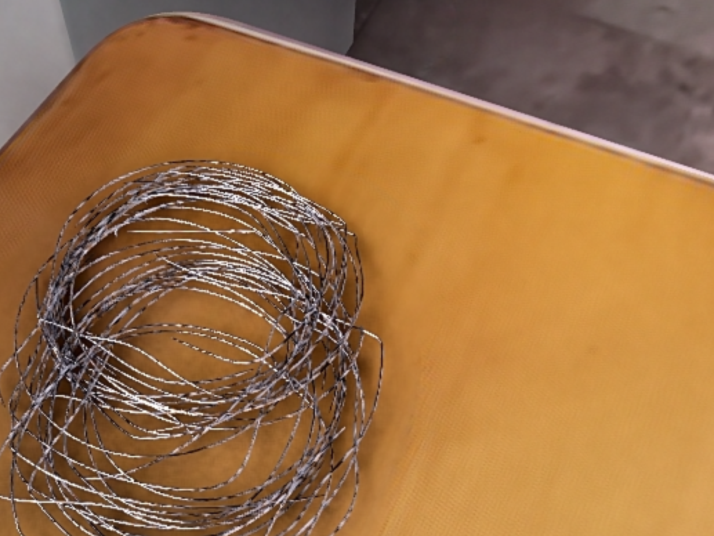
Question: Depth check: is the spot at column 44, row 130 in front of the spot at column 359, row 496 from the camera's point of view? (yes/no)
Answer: no

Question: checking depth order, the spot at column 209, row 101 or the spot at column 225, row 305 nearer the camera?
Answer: the spot at column 225, row 305

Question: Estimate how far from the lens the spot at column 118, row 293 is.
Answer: 10.5 inches

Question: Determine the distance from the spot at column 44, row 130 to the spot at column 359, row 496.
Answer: 6.3 inches

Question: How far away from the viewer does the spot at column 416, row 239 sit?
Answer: 11.2 inches

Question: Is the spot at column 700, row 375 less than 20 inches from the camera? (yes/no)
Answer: yes

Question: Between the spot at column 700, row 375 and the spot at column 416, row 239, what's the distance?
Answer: 3.5 inches

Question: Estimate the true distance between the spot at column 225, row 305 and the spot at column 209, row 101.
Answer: 3.3 inches

